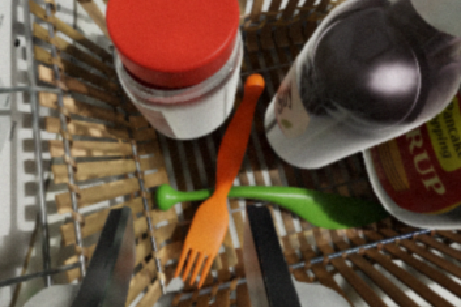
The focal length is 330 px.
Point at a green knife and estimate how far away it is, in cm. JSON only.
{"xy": [346, 217], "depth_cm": 24.5}
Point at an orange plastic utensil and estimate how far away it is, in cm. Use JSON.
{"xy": [206, 231], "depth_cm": 22.7}
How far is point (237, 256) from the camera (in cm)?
24.1
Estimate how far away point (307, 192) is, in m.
0.243
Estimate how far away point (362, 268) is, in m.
0.212
